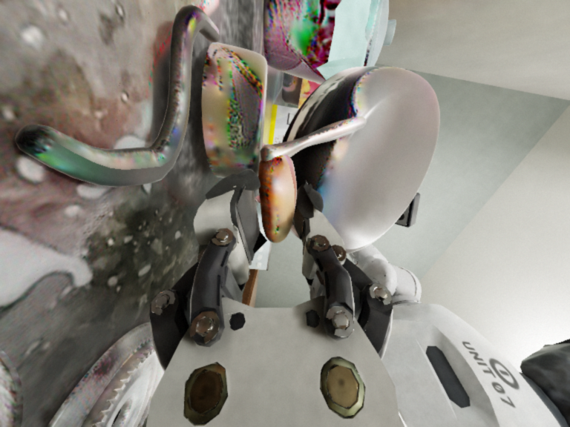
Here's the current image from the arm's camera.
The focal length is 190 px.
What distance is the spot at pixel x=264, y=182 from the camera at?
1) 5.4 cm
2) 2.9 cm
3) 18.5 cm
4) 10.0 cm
4)
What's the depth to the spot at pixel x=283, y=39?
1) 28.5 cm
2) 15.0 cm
1)
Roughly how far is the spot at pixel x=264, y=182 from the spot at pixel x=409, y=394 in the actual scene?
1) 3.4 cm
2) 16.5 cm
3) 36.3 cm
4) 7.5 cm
3)
